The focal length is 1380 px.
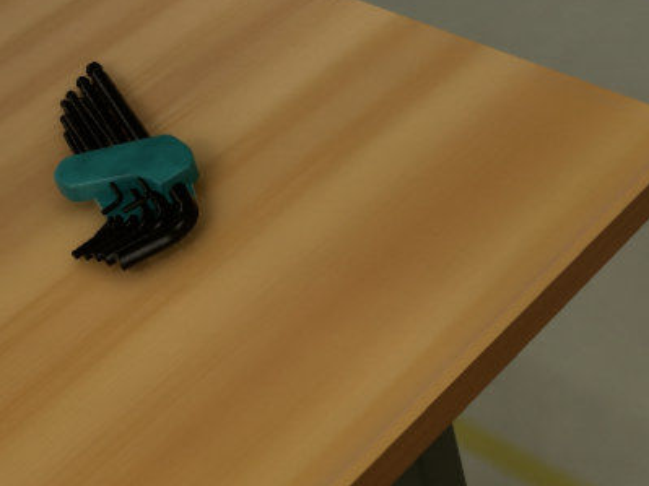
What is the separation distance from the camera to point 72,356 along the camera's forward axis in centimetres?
64.8

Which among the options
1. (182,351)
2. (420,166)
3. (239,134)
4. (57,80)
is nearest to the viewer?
(182,351)

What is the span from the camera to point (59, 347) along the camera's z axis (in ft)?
2.148

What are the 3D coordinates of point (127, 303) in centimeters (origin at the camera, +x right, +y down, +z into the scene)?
(-9.3, 2.9, 66.7)

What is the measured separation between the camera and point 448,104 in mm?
728

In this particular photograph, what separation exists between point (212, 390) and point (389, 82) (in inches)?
8.83

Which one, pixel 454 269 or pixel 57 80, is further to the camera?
pixel 57 80

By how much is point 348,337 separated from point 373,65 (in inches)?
8.09

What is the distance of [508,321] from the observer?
1.987 feet

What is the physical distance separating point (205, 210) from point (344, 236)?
79 mm

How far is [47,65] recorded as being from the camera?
83.6 centimetres

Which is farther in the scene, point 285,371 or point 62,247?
point 62,247

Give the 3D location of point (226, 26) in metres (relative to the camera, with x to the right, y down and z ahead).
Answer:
(-0.058, -0.129, 0.828)

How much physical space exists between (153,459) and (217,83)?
266 millimetres

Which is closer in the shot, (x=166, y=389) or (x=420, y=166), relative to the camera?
(x=166, y=389)

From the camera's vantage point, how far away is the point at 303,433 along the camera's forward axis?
0.584 metres

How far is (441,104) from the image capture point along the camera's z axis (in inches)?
28.72

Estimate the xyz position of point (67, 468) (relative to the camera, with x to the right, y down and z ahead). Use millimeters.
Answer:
(-109, 96, 598)

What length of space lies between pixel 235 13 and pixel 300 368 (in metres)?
0.300

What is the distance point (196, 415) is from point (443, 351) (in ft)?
0.362

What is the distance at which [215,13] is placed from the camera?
0.841 meters

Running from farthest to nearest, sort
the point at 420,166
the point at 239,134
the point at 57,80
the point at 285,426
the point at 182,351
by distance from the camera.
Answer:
the point at 57,80 → the point at 239,134 → the point at 420,166 → the point at 182,351 → the point at 285,426

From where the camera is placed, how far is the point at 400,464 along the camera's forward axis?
0.581 meters
